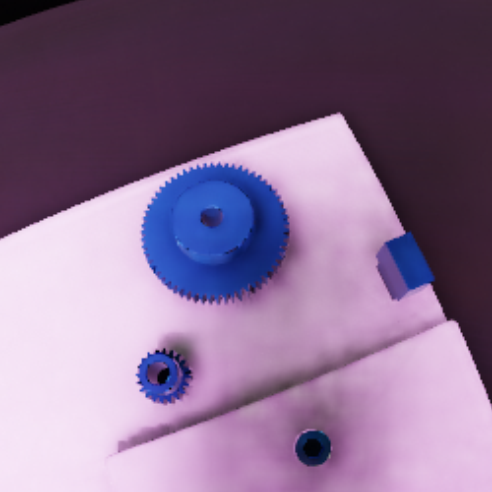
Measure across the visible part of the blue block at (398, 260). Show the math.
True size ≈ 2.2 cm
Opposite edges: (388, 240), (415, 292)
Size in the image = sqrt((415 - 388)^2 + (292 - 240)^2) = 59 px
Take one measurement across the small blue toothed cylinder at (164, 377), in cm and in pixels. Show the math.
True size ≈ 2.1 cm
Opposite edges: (158, 403), (171, 350)
Size in the image = sqrt((171 - 158)^2 + (403 - 350)^2) = 55 px
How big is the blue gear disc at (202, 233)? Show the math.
True size ≈ 6.2 cm
Opposite edges: (140, 233), (289, 233)
Size in the image = 289 - 140 = 149 px
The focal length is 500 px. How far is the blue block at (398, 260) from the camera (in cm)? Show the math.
Depth = focal length * true size / size in the image = 500 * 2.2 / 59 = 18.6 cm
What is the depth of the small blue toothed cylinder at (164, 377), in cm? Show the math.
Depth = focal length * true size / size in the image = 500 * 2.1 / 55 = 19.1 cm
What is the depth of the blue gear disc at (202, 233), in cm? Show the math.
Depth = focal length * true size / size in the image = 500 * 6.2 / 149 = 20.8 cm
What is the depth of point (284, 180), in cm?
21.8
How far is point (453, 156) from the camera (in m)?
0.226
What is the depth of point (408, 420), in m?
0.179
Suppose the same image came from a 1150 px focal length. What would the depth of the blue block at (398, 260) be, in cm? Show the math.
Depth = focal length * true size / size in the image = 1150 * 2.2 / 59 = 42.9 cm
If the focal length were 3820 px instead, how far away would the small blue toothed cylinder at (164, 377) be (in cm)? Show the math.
Depth = focal length * true size / size in the image = 3820 * 2.1 / 55 = 145.9 cm
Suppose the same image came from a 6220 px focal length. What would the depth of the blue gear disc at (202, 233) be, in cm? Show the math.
Depth = focal length * true size / size in the image = 6220 * 6.2 / 149 = 258.8 cm
